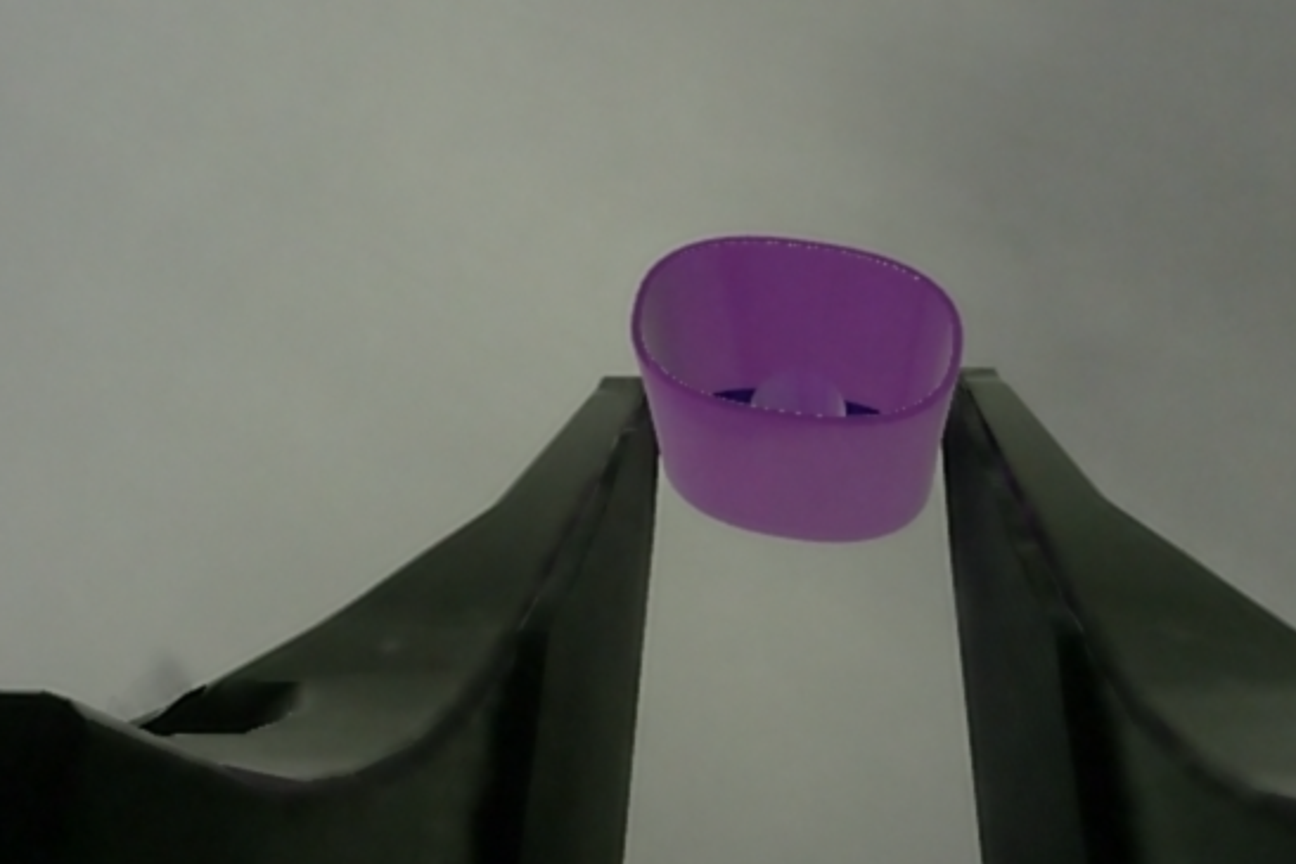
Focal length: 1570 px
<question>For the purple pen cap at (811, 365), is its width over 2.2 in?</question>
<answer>no</answer>
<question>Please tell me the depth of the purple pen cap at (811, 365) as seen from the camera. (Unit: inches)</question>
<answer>5.9</answer>
